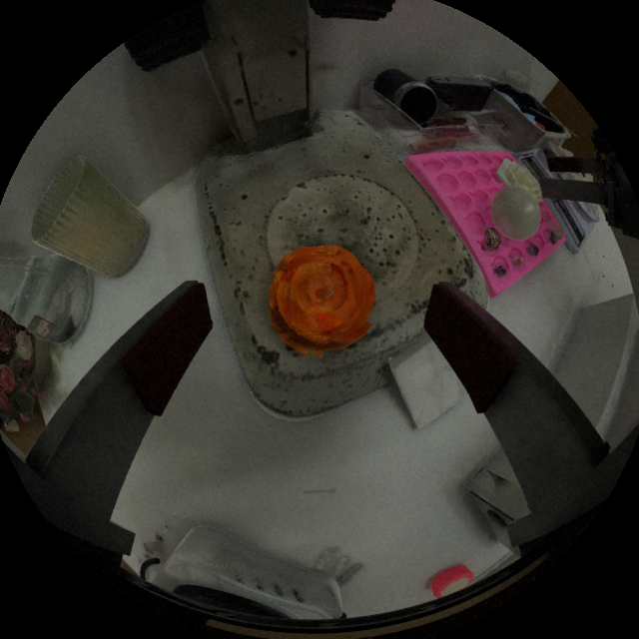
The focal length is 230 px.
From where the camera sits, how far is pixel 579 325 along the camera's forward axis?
14.2cm

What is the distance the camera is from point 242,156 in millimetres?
144

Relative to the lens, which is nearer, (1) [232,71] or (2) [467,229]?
(1) [232,71]

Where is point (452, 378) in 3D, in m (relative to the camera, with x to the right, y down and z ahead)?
(0.088, 0.039, 0.133)

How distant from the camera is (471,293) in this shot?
0.132 m

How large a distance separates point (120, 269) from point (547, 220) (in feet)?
1.460

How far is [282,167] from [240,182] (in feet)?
0.105

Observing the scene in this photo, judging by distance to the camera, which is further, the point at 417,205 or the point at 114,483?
the point at 417,205

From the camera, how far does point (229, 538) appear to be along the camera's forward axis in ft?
0.369

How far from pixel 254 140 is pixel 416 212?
0.141 m

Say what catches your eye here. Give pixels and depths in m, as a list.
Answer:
- dark rectangular slab [439,93]: 0.131 m
- off-white ball [511,222]: 0.125 m
- orange rose [300,331]: 0.111 m
- ribbed cup [105,240]: 0.109 m

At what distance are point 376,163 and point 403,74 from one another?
4.81 inches

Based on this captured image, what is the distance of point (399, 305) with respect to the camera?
129 mm

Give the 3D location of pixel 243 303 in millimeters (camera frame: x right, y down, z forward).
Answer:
(-43, -9, 127)

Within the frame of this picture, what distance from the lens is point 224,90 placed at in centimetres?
8.4

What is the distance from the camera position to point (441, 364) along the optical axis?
0.421 ft

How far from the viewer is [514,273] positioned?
14.7 centimetres

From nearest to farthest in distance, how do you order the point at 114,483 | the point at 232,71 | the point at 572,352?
the point at 114,483
the point at 232,71
the point at 572,352
